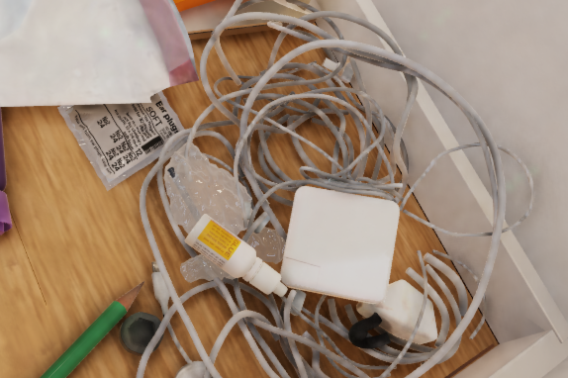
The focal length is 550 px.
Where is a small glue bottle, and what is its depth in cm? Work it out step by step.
Position in the image: (236, 258)
Opposite edges: (194, 226), (256, 272)
Span in the image = sqrt((256 - 194)^2 + (272 - 226)^2) = 77 px
Real span: about 5.0 cm
Distance = focal length * real span / span in the image = 550 * 5.0 / 77 = 35.7 cm
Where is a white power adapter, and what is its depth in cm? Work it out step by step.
Position in the image: (321, 229)
Opposite edges: (287, 235), (392, 254)
Span in the image = sqrt((392 - 287)^2 + (254 - 235)^2) = 107 px
Real span: about 7.3 cm
Distance = focal length * real span / span in the image = 550 * 7.3 / 107 = 37.5 cm
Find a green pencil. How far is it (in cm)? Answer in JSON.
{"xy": [94, 336], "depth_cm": 32.7}
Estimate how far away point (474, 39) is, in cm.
43.2
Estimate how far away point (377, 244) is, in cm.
37.6
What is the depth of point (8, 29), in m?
0.371
